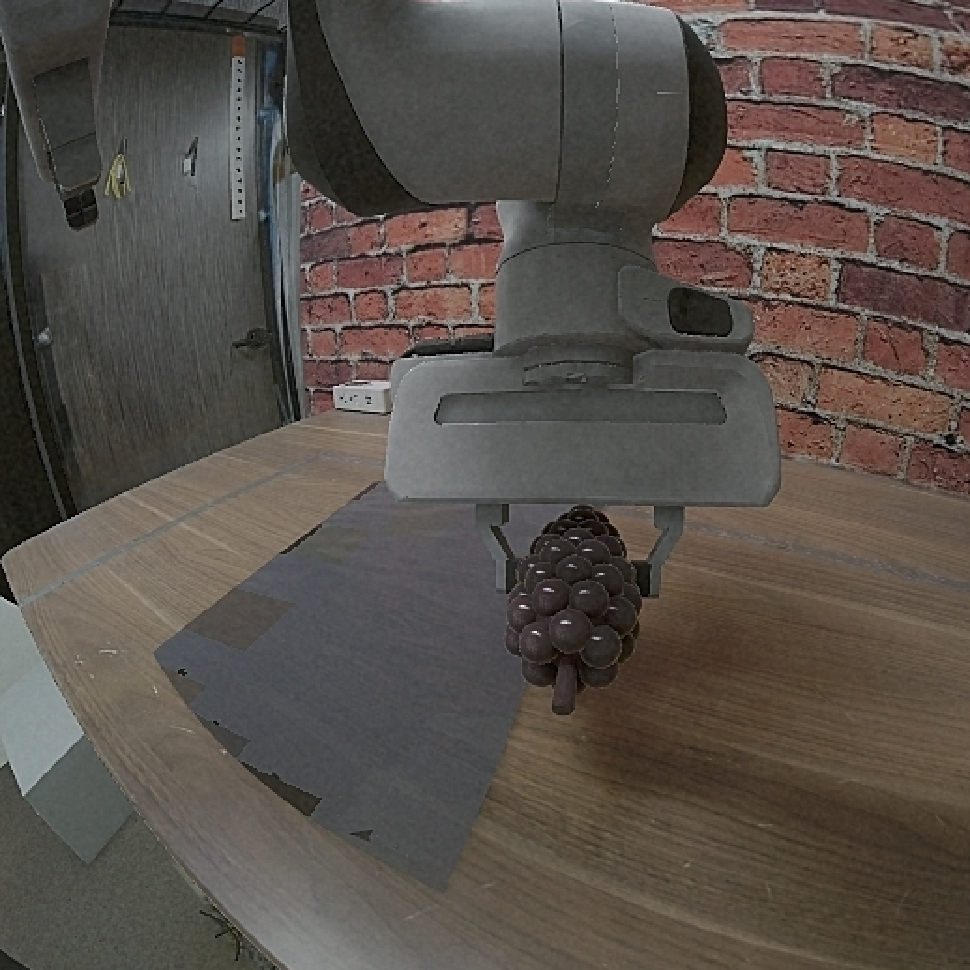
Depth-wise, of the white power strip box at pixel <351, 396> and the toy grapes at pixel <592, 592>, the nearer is the toy grapes.
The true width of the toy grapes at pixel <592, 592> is 6.8 cm.
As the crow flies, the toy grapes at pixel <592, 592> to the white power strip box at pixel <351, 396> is 83.8 cm.
